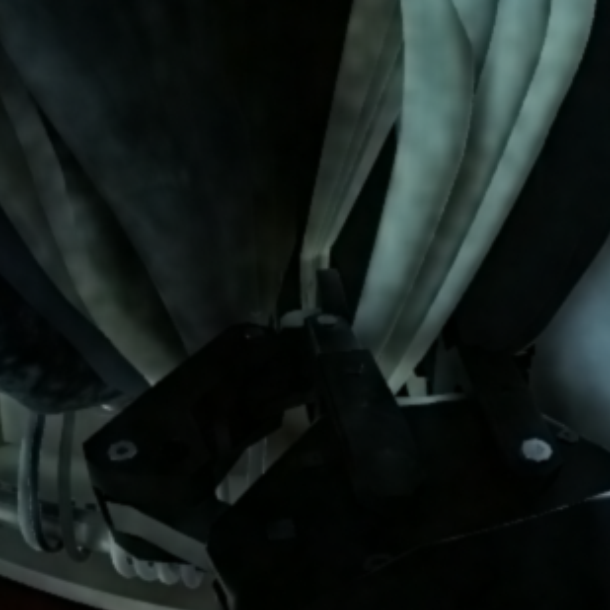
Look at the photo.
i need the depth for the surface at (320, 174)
212mm.
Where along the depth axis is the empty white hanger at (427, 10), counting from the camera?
55mm.
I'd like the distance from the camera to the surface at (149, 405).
95mm.
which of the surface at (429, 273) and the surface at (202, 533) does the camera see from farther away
The surface at (429, 273).
